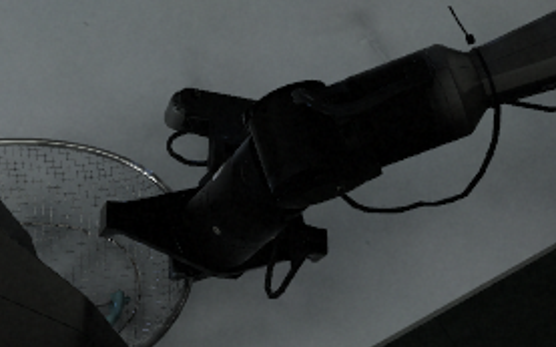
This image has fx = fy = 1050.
**Question:** How far is the surface at <280, 341> from where the picture was taken?
**Answer:** 844 millimeters

**Question:** How far is the surface at <364, 263> from where the picture was taken?
**Answer:** 881 millimeters

**Question:** How far is the surface at <243, 289> from where the picture was taken?
**Answer:** 865 millimeters

**Question:** How far is the surface at <554, 319> from where the picture was taken?
**Answer:** 1672 millimeters

**Question:** How far is the surface at <121, 77> from where the picture was taken?
**Answer:** 962 millimeters

**Question:** How far is the surface at <400, 107> from where the picture was taken?
**Answer:** 586 millimeters

**Question:** Give me the depth of the surface at <540, 337>.
**Answer:** 1656 millimeters

